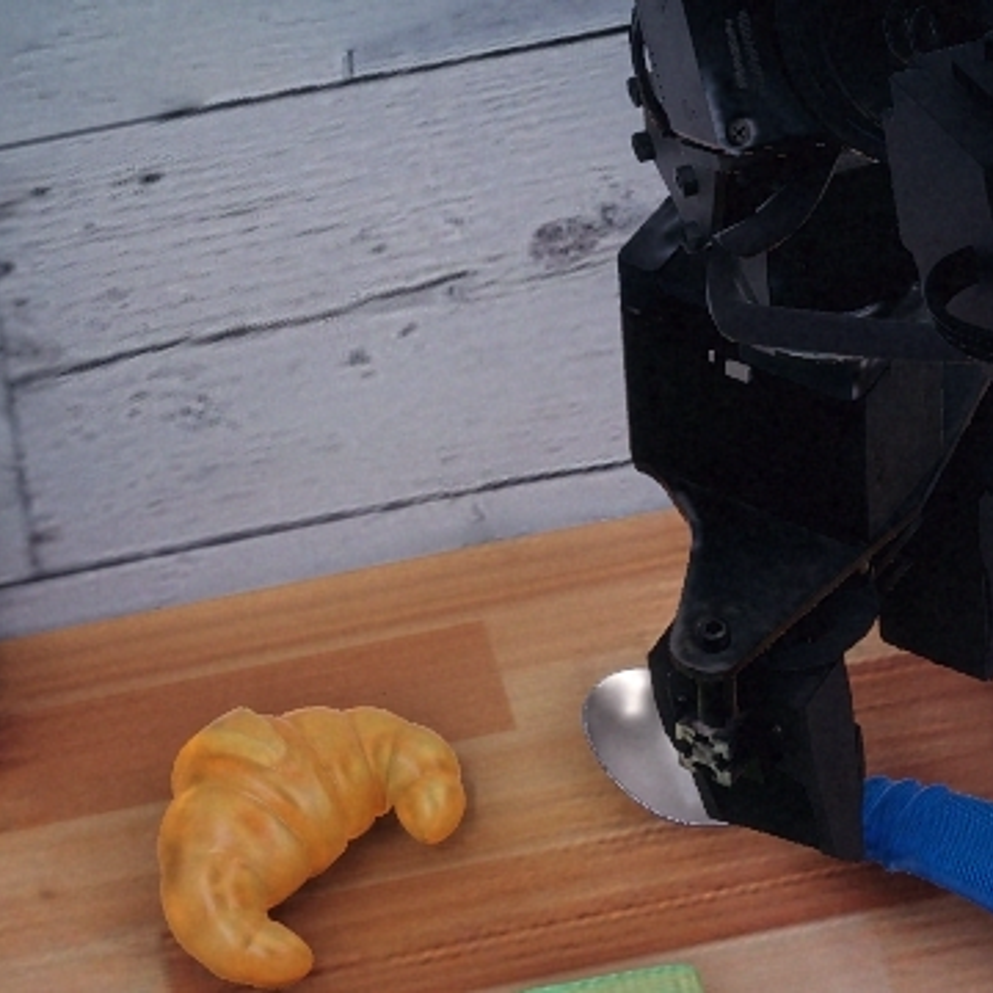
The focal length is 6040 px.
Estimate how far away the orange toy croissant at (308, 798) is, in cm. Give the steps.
Real size: about 5.8 cm
Edge pixels: (172, 932), (394, 714)
Apparent size = sqrt((394 - 172)^2 + (932 - 714)^2) = 311 px
Depth = focal length * real size / apparent size = 6040 * 5.8 / 311 = 112.6 cm
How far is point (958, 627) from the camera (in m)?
1.04
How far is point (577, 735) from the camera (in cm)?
109.8
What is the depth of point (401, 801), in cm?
107.8
